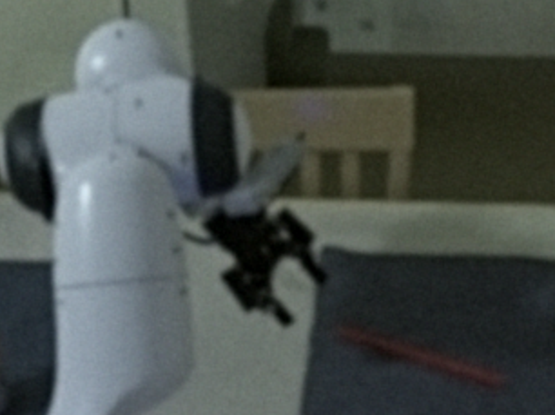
How far back from the lens is the surface at (332, 176) (metres)? Number only.
3.64
How far from the surface at (385, 368) is the blue placemat located at (358, 385) (metres)? Number only.
0.04
Say which is more distant from the camera: the blue placemat located at (358, 385) or the surface at (156, 75).
blue placemat located at (358, 385)
What's the depth of the surface at (80, 261) in this frame (metres)? Number only.
1.27
Calculate the distance from the surface at (80, 261) to the surface at (233, 194). Answer in metres. Number only.
0.55
What's the depth of the surface at (233, 194) in this frame (metres)? Number only.
1.80
